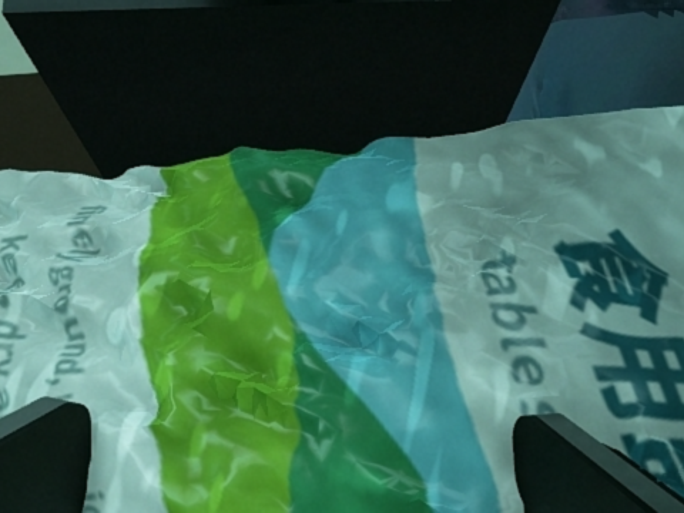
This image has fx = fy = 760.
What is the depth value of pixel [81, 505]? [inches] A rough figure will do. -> 5
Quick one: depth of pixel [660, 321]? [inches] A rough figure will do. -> 6
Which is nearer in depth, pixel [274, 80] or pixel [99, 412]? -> pixel [99, 412]
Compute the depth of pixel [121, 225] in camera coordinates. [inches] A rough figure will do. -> 6
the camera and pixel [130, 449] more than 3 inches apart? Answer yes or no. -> Yes.
